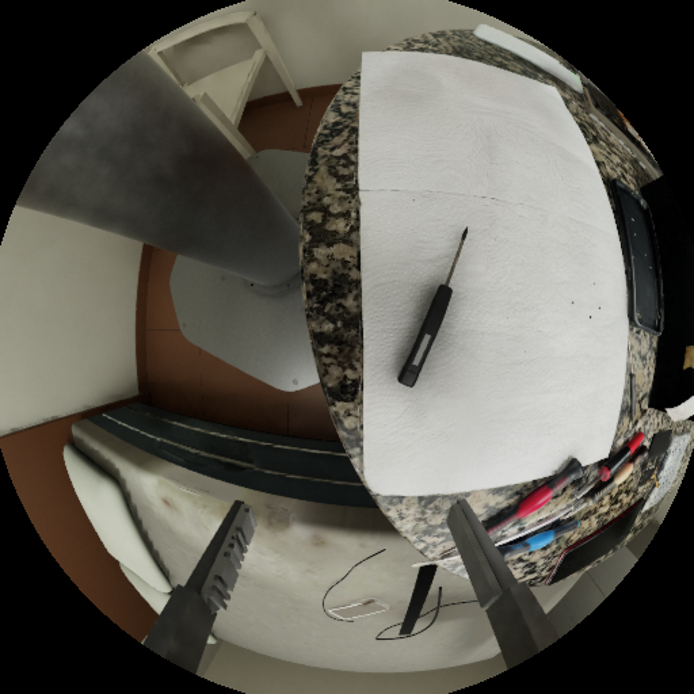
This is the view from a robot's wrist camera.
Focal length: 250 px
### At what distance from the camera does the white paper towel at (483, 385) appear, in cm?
12.9 cm from the camera.

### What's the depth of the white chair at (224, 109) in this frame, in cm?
Maybe 45.8 cm.

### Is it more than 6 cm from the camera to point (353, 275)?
yes

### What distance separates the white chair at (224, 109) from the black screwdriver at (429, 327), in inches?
Close to 36.3 in.

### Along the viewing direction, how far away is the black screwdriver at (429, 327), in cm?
Its depth is about 12.2 cm.

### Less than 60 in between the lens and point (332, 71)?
yes

